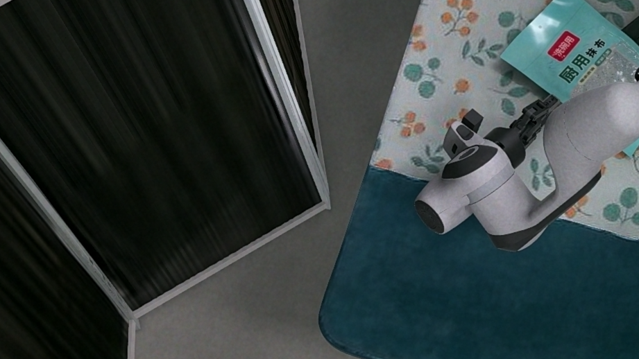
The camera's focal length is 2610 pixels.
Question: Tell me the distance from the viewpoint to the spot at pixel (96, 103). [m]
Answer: The camera is 4.1 m from the spot at pixel (96, 103).

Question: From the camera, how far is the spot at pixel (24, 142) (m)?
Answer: The camera is 4.1 m from the spot at pixel (24, 142).

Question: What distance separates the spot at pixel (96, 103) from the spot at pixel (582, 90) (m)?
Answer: Around 0.9 m.

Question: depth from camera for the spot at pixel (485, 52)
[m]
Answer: I'd estimate 4.6 m.

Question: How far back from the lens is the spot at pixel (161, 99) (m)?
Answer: Looks like 4.3 m.

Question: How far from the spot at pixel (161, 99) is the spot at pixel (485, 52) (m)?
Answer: Around 0.6 m.

